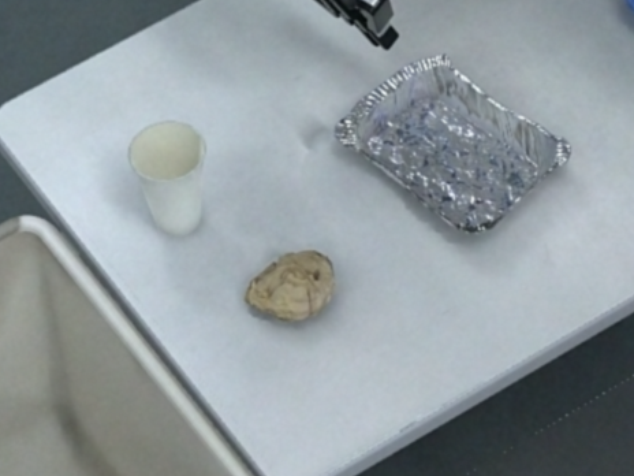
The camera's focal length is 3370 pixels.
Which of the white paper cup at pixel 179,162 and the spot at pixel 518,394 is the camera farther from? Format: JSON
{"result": "spot at pixel 518,394"}
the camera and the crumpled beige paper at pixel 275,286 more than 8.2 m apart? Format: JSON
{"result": false}
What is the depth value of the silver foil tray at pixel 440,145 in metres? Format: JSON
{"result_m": 3.49}
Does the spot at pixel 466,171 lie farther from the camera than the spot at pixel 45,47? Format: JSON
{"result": false}
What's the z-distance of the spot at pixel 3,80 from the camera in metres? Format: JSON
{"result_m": 4.58}
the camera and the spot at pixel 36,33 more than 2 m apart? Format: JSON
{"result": true}
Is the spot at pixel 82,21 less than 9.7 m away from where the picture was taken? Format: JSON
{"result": true}
